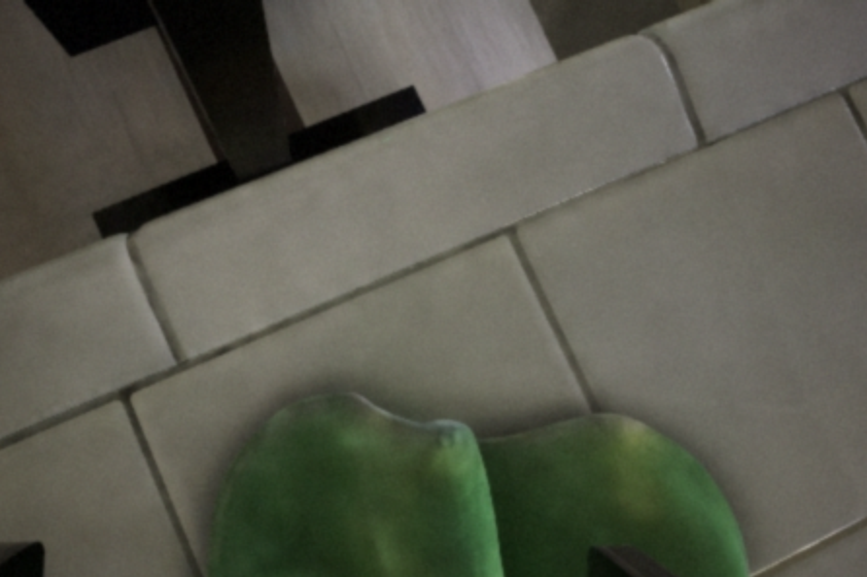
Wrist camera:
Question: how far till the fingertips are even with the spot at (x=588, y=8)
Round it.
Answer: 8 in.

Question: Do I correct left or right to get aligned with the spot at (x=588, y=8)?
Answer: Right.

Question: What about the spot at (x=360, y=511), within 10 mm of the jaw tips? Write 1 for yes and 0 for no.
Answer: 0

